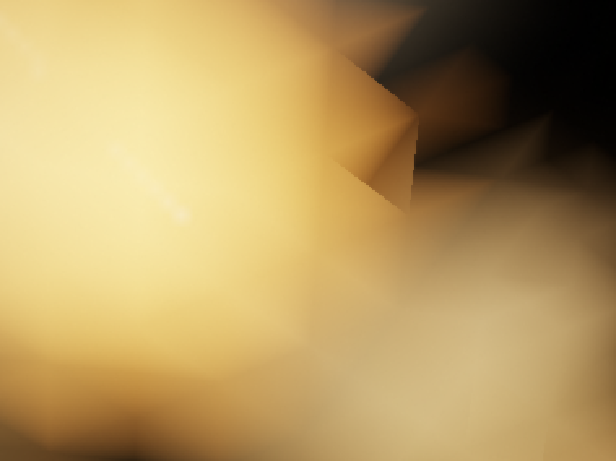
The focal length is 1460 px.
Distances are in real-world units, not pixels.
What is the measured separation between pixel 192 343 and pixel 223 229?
0.324ft

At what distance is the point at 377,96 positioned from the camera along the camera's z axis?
40.52 inches

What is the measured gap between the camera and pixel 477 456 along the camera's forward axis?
1.176 meters

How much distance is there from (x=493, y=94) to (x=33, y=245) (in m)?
0.348

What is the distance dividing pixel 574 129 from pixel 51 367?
429 mm

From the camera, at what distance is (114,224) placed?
1061 millimetres

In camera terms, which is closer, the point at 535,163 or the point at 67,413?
the point at 535,163

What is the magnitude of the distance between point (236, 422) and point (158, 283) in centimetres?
13.7

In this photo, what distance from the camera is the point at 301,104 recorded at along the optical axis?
40.49 inches

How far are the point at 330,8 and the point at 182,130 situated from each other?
13.6cm

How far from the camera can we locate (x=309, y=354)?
112.2 cm

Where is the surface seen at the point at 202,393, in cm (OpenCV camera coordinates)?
(-8.1, 12.5, 113.1)

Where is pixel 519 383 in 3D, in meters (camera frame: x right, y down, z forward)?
(0.166, 0.121, 1.147)

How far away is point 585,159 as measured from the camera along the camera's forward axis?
3.486ft

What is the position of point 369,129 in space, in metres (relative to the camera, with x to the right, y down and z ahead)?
(0.044, -0.072, 1.040)

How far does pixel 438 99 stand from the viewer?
3.390 ft

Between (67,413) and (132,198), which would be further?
(67,413)

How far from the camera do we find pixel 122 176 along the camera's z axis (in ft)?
3.426

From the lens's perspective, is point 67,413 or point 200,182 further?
point 67,413

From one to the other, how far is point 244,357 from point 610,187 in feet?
0.998

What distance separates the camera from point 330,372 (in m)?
1.131
